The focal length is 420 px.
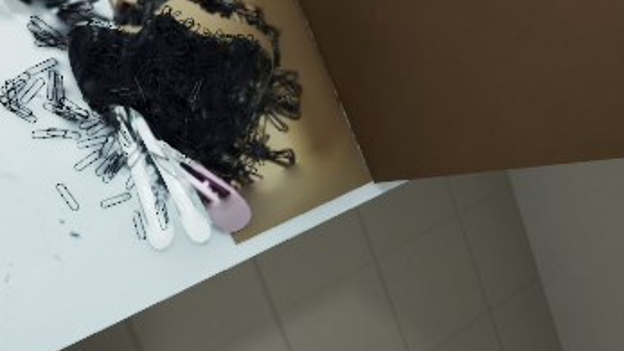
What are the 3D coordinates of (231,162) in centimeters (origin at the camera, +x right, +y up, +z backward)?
(-8.8, 1.3, -42.3)

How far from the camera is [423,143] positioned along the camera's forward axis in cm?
43.6

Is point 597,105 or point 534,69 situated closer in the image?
point 597,105

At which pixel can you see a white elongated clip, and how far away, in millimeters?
(187,215), 403 millimeters

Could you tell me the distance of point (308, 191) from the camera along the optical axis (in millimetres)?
482

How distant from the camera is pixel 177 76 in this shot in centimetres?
37.8

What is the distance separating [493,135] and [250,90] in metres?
0.22

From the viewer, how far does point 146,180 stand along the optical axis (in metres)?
0.38

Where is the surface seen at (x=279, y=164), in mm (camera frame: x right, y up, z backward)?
(-41, 12, -467)

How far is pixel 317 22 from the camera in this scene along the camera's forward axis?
485 mm

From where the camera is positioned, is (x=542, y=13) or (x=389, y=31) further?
(x=389, y=31)

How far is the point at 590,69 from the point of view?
11.73 inches

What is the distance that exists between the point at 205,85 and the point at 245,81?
0.04m

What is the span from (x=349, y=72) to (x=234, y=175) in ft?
0.56

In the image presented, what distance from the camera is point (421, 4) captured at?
372 mm

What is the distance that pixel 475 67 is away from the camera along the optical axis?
35.8 centimetres

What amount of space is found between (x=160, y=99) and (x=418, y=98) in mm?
242
